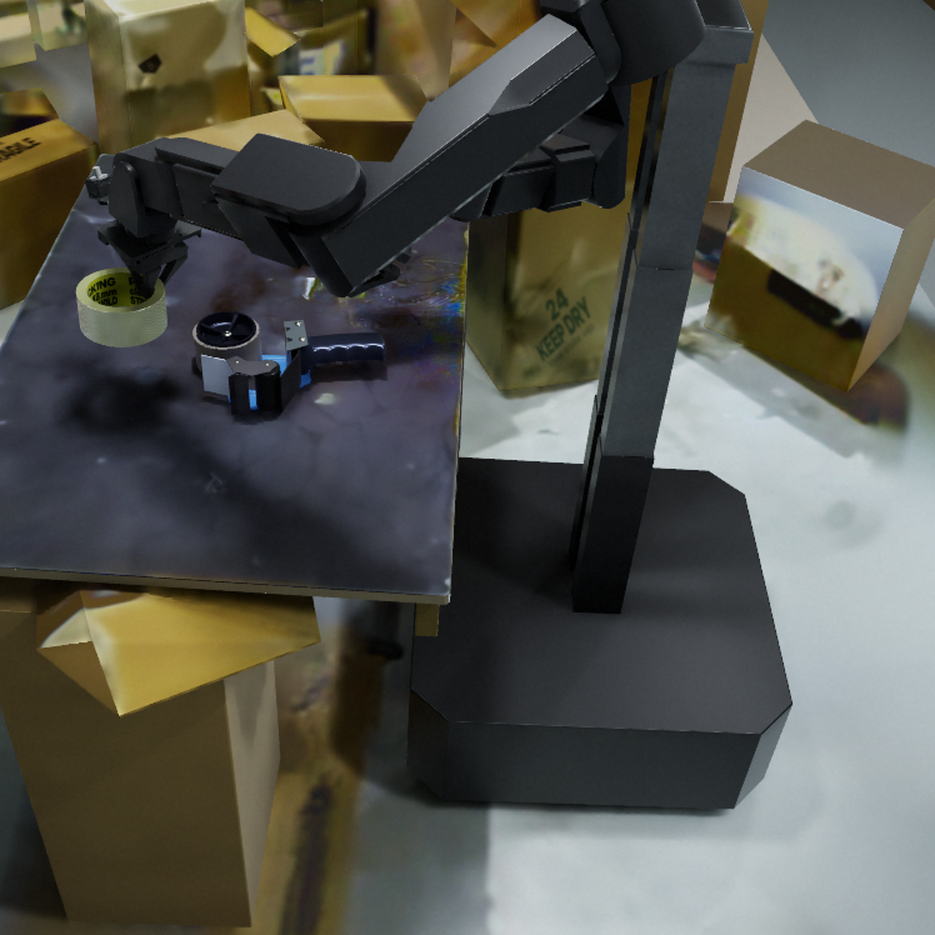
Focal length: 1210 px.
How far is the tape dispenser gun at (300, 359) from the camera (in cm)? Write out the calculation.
True size: about 20.8 cm
Opposite edges: (217, 393), (367, 332)
Size in the image = sqrt((367 - 217)^2 + (393 - 332)^2) = 162 px
Distance from the camera = focal length * true size / size in the image = 1210 * 20.8 / 162 = 155.4 cm
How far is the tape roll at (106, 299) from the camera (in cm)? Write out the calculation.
True size: about 9.8 cm
Opposite edges: (78, 310), (166, 304)
Size in the image = sqrt((166 - 78)^2 + (310 - 304)^2) = 88 px
Distance from the camera = focal length * true size / size in the image = 1210 * 9.8 / 88 = 134.8 cm
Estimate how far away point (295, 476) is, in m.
1.444
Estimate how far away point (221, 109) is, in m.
2.767
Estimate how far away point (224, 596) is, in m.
1.337
